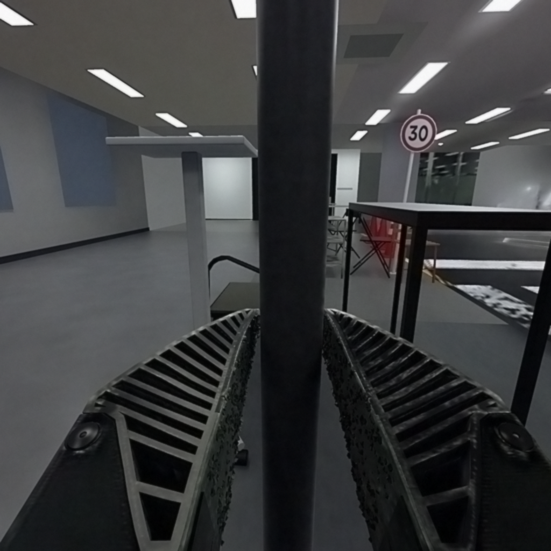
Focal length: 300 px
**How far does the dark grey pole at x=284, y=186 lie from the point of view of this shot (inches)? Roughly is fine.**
About 3 in

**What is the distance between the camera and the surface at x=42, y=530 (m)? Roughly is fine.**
About 0.04 m

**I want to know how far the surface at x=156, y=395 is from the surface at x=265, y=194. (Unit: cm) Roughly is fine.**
About 5 cm

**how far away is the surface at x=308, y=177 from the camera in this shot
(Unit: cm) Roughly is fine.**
About 7 cm

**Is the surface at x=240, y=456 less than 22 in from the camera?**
No

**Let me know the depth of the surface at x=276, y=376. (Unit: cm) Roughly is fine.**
About 8 cm

